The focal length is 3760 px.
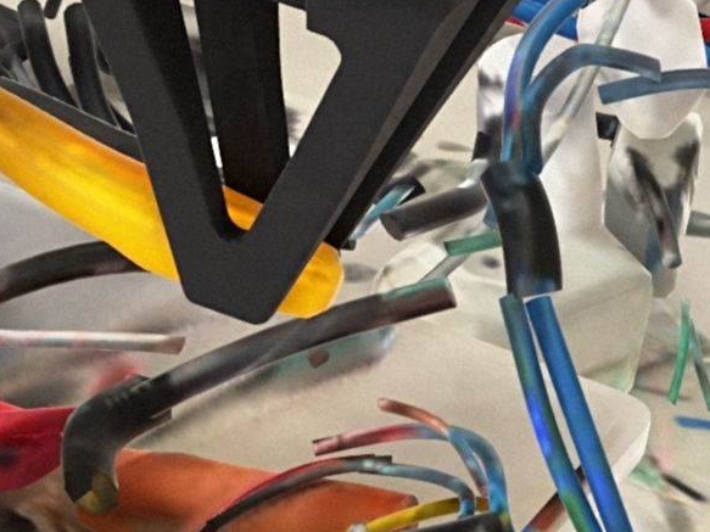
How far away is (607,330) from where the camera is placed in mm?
773

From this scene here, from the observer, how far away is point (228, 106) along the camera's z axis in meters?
0.612

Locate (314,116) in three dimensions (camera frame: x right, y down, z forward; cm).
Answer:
(-0.6, -2.3, 56.8)

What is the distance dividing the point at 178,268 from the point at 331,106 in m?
0.049

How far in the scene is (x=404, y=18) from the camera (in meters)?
0.546

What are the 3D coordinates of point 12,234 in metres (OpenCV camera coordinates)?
(-0.065, -0.006, 0.712)

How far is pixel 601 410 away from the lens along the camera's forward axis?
67.3cm

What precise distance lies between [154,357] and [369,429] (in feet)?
0.176

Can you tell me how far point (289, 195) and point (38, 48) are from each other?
11.43 inches

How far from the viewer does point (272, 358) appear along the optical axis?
66.5 centimetres

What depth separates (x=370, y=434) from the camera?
2.208ft

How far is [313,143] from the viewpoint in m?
0.572

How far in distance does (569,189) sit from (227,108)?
18.2 cm

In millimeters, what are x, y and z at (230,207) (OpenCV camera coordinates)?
(-20, -9, 604)

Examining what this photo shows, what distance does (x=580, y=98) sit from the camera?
2.277ft

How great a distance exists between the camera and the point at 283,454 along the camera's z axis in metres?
0.702

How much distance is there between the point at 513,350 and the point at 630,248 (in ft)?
0.617
